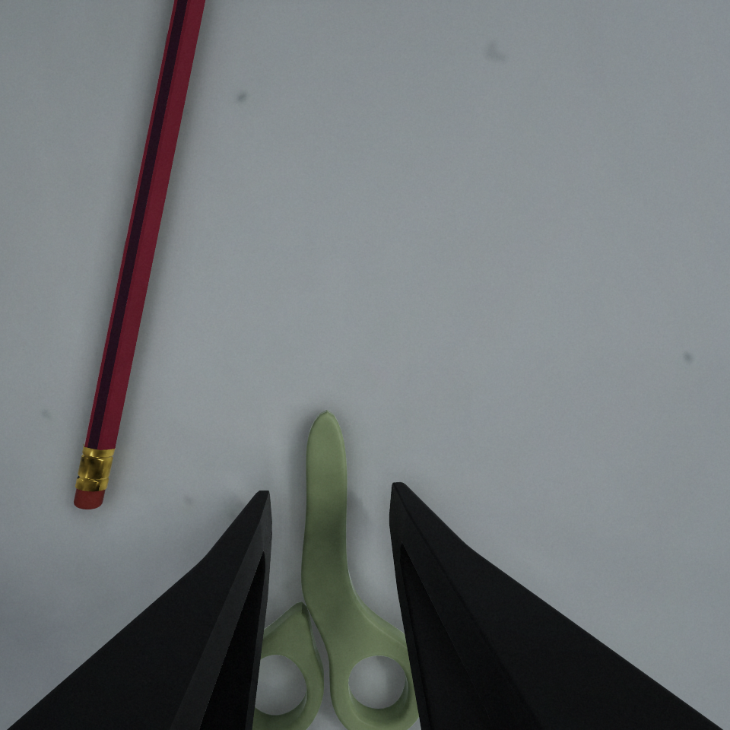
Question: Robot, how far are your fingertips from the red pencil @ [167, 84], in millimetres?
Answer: It's 121 millimetres.

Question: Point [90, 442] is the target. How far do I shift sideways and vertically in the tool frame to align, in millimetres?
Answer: It's 64 millimetres to the left and 15 millimetres up in the gripper's frame.

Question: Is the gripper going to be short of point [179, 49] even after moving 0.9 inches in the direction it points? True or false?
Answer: True.

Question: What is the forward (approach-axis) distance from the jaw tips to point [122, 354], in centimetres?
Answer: Still 2.0 centimetres.

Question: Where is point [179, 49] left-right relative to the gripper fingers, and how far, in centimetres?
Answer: Just about 3.9 centimetres to the left.

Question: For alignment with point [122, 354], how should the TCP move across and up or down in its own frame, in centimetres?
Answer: In gripper coordinates, pointing the fingers straight at point [122, 354] calls for a shift of 5.6 centimetres to the left and 3.5 centimetres up.

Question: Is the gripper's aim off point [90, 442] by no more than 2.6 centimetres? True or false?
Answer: False.

